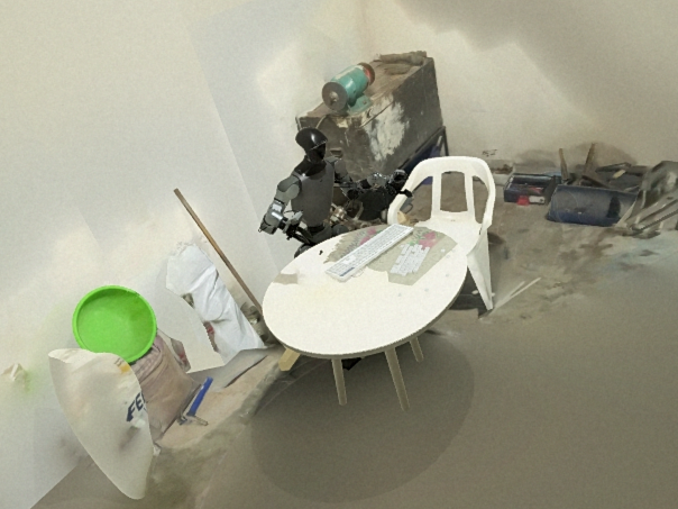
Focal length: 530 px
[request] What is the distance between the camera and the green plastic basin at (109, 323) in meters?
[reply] 2.69 m
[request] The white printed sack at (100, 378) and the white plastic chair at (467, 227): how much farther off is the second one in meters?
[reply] 0.76 m
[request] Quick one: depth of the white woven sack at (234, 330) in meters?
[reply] 2.86 m
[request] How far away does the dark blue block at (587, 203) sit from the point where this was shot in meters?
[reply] 3.40 m
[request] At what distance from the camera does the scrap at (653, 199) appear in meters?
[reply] 3.30 m
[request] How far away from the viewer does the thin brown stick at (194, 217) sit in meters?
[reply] 2.72 m
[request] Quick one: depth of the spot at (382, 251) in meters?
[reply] 2.32 m
